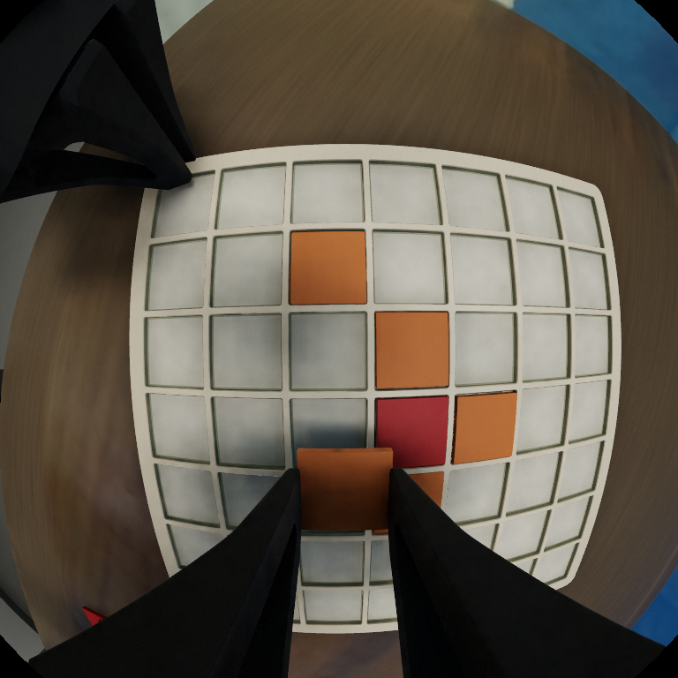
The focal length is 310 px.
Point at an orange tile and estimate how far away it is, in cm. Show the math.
Location: (399, 335)
Edges: (411, 312), (412, 387)
Size in the image = √((412 - 411)² + (387 - 312)²) = 75 px
Real size ≈ 2.6 cm
Distance from the camera = focal length · real size / size in the image = 310 · 2.6 / 75 = 10.7 cm
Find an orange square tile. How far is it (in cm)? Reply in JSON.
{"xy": [334, 500], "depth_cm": 7.8}
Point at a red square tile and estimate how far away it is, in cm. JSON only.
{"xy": [425, 444], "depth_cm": 10.3}
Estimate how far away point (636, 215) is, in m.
0.112
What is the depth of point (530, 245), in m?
0.107
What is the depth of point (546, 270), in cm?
10.7
